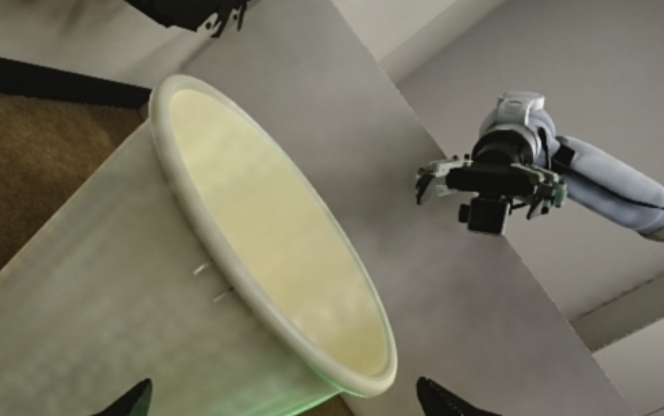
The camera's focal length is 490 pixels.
what is distance of the white trash bin at 199,218 to the camera
Report lengths in metres.
0.232 m
Please tell me the depth of the surface at 124,11 as seen from the camera. Report lengths in metres.
0.622 m
Find the distance between the surface at 423,299 and the camera. Report lengths in metres.
0.872 m
depth from camera for the surface at 393,262
Report lengths in metres.
0.869 m
